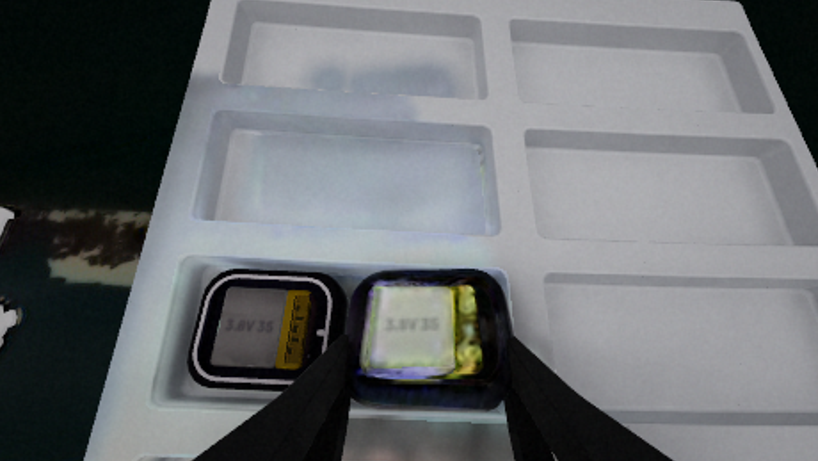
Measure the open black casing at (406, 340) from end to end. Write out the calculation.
Real size ≈ 4.6 cm
Endpoints: (348, 340), (506, 340)
Size in the image = 506 - 348 = 158 px
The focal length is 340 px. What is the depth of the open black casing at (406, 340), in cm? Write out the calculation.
Depth = focal length × real size / size in the image = 340 × 4.6 / 158 = 9.9 cm
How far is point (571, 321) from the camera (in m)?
0.127
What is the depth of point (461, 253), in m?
0.122
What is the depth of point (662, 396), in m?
0.119
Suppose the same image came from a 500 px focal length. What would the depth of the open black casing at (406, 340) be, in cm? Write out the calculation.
Depth = focal length × real size / size in the image = 500 × 4.6 / 158 = 14.6 cm
